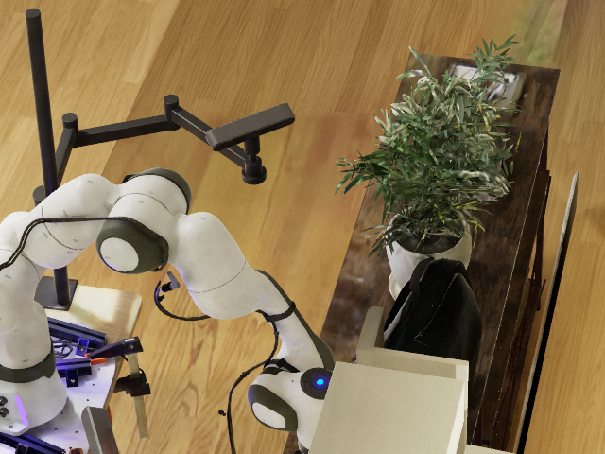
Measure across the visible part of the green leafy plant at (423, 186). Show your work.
Real span ≈ 40.3 cm
Endpoints: (367, 257), (490, 103)
Apparent span = √((490 − 367)² + (257 − 103)²) = 197 px
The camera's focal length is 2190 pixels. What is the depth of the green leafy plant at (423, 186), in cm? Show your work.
Depth = focal length × real span / apparent span = 2190 × 40.3 / 197 = 448.0 cm
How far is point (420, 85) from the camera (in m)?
4.521
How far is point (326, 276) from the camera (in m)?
5.647
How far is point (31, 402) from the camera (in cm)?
401.2
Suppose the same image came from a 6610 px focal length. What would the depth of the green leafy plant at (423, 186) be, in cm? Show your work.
Depth = focal length × real span / apparent span = 6610 × 40.3 / 197 = 1352.2 cm
